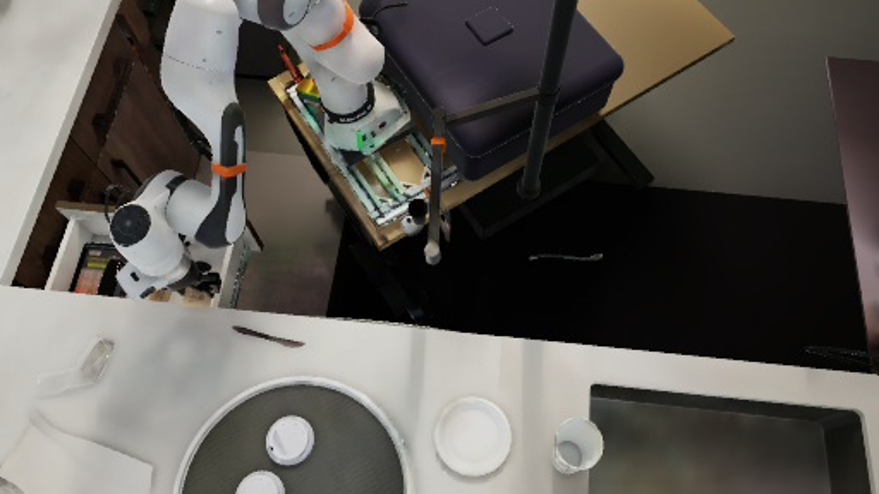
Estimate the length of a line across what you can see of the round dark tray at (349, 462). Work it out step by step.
True span ~ 39.8 cm
Edge pixels: (195, 434), (400, 434)
Span in pixels = 400 - 195 = 205 px
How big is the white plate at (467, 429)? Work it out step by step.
True span ~ 15.3 cm
Edge pixels: (444, 408), (501, 464)
Span in pixels = sqrt((501 - 444)**2 + (464 - 408)**2) = 80 px
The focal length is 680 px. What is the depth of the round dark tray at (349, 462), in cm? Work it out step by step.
Depth = focal length * true span / span in pixels = 680 * 39.8 / 205 = 132.0 cm
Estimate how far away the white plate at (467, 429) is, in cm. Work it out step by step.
Depth = focal length * true span / span in pixels = 680 * 15.3 / 80 = 130.1 cm
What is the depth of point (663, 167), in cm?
260.2
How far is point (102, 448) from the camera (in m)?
1.323
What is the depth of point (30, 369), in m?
1.401
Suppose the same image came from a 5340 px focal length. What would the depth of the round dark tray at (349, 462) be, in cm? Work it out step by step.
Depth = focal length * true span / span in pixels = 5340 * 39.8 / 205 = 1036.7 cm
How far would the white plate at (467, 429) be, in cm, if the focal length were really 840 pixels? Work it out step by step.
Depth = focal length * true span / span in pixels = 840 * 15.3 / 80 = 160.7 cm
